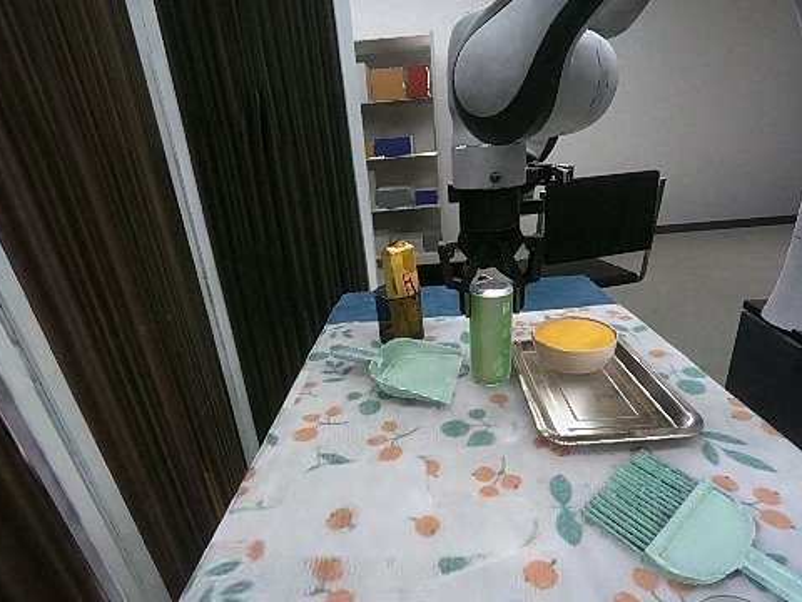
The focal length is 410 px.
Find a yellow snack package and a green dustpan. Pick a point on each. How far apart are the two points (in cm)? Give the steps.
Yellow snack package: at (396, 268), depth ≈ 67.1 cm
Green dustpan: at (423, 370), depth ≈ 62.5 cm
Difference across the image ≈ 16.5 cm
Depth difference = 67.1 - 62.5 = 4.6 cm
Total distance = sqrt(difference across the image^2 + depth difference^2) = sqrt(16.5^2 + 4.6^2) = 17.1 cm
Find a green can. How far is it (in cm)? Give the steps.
Location: (482, 296)
Edge pixels: (491, 279), (491, 386)
Span in the image = 386 - 279 = 107 px
Physical span ≈ 14.8 cm
Distance = focal length * physical span / span in the image = 410 * 14.8 / 107 = 56.7 cm
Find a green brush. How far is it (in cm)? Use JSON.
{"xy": [687, 540], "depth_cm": 33.8}
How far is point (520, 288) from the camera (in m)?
0.541
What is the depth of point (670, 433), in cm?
43.8
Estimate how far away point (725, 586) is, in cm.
31.0
